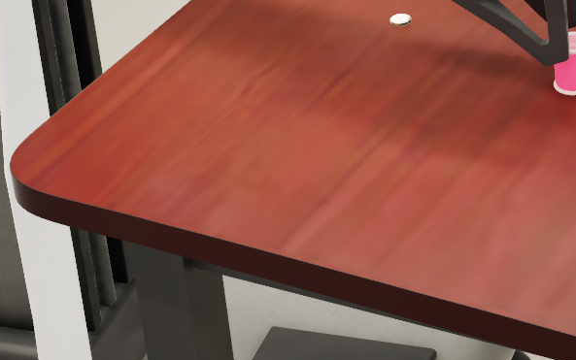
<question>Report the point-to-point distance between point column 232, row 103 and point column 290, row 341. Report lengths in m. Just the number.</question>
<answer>0.72</answer>
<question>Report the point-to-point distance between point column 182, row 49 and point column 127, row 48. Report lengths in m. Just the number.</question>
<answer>1.52</answer>
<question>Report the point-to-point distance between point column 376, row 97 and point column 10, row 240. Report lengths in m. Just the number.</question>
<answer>0.64</answer>
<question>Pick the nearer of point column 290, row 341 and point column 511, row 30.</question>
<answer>point column 511, row 30</answer>
